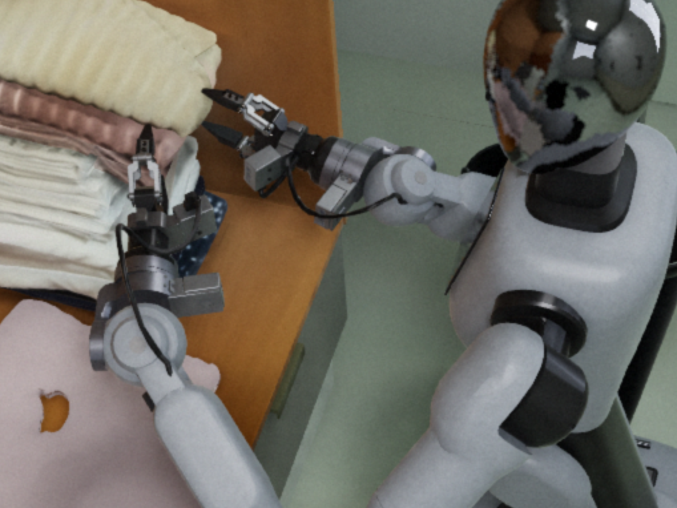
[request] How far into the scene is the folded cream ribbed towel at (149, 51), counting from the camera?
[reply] 1.77 metres
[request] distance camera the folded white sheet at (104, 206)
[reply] 1.80 metres
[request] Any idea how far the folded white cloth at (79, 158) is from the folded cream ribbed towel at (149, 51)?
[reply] 0.18 metres
